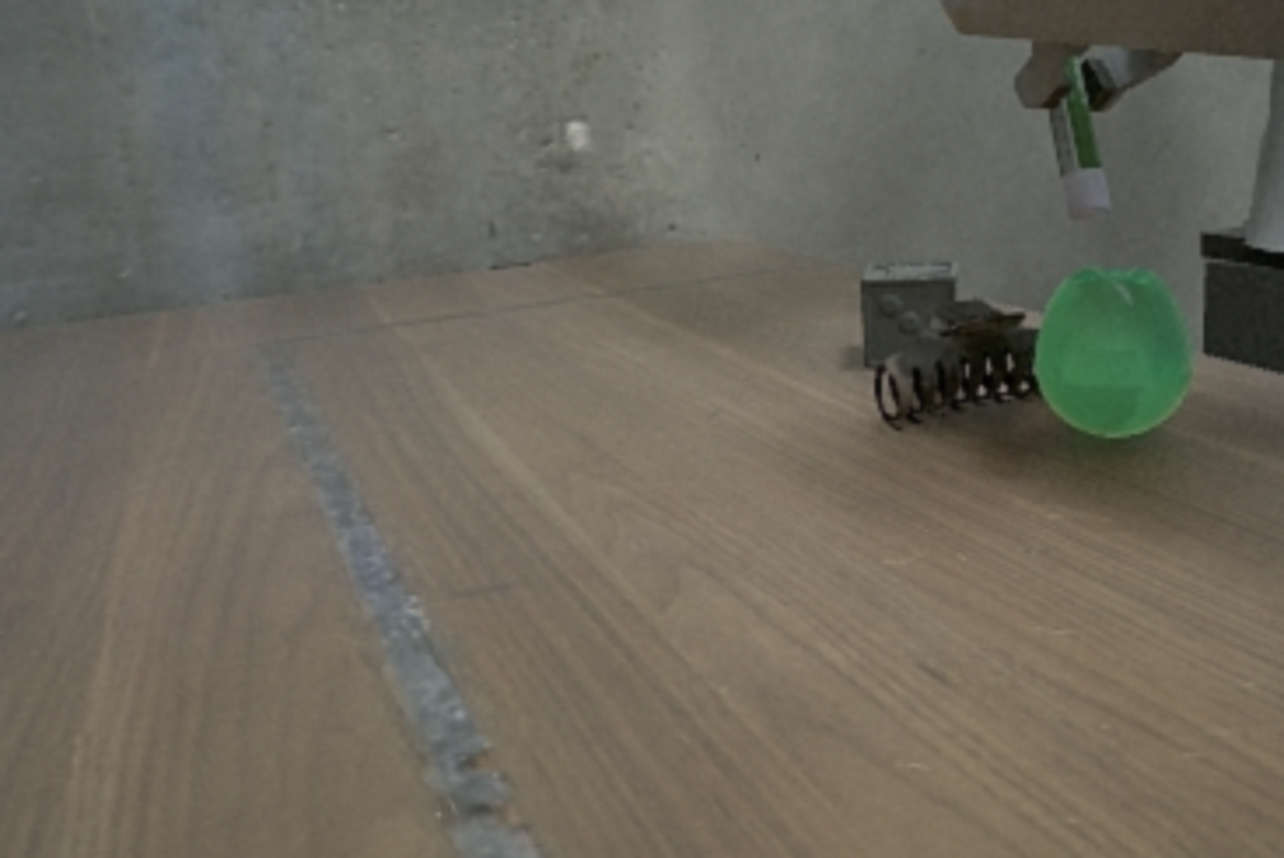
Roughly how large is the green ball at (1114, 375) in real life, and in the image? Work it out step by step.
Actual span ≈ 7.4 cm
Edges: (1114, 270), (1114, 437)
Apparent span = 437 - 270 = 167 px
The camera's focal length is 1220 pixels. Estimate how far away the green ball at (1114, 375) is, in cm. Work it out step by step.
Depth = focal length * actual span / apparent span = 1220 * 7.4 / 167 = 54.1 cm
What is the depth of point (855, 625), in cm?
39.6
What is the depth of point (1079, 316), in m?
0.535
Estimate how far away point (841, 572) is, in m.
0.437
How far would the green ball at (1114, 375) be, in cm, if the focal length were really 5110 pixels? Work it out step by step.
Depth = focal length * actual span / apparent span = 5110 * 7.4 / 167 = 226.4 cm
